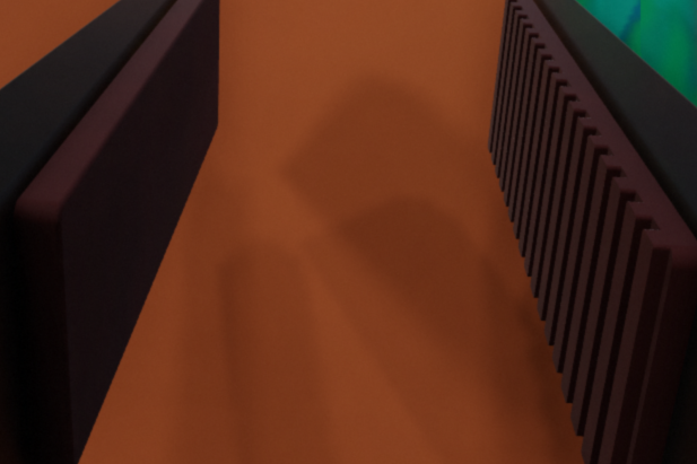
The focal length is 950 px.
Depth aside, aligning with the point at (303, 176) needs a move of 0 inches left and 1 inch down.
